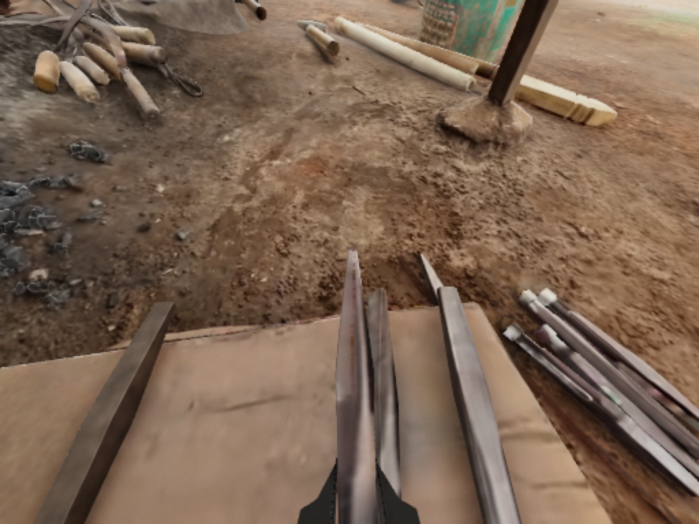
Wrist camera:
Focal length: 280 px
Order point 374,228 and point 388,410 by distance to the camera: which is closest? Point 388,410.
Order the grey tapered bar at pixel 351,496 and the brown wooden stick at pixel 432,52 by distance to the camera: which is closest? The grey tapered bar.
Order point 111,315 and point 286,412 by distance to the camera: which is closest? Point 286,412.
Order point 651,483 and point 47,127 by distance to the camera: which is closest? Point 651,483.
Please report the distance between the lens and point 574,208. Roughly 0.510 m.
